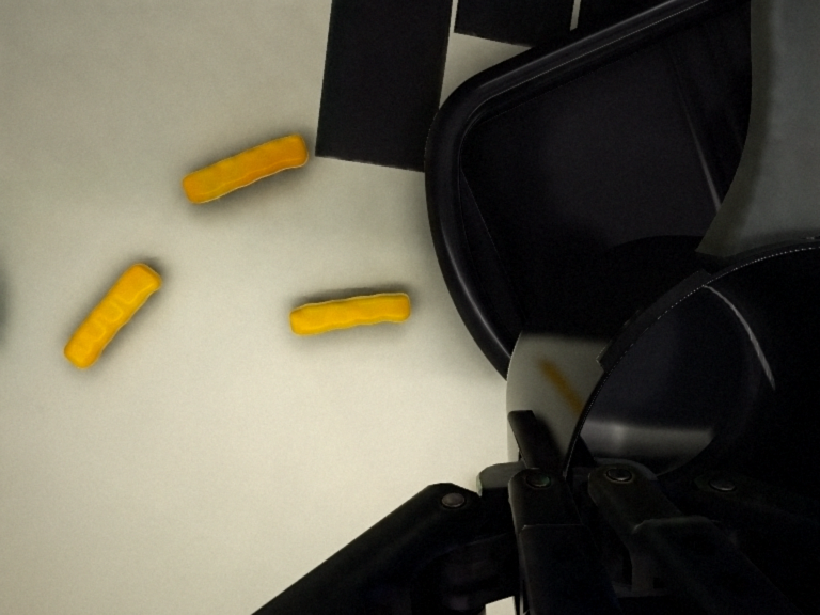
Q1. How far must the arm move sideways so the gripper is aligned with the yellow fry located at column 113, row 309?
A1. 15.9 cm left.

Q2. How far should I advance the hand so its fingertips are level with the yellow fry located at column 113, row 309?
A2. 9.1 cm.

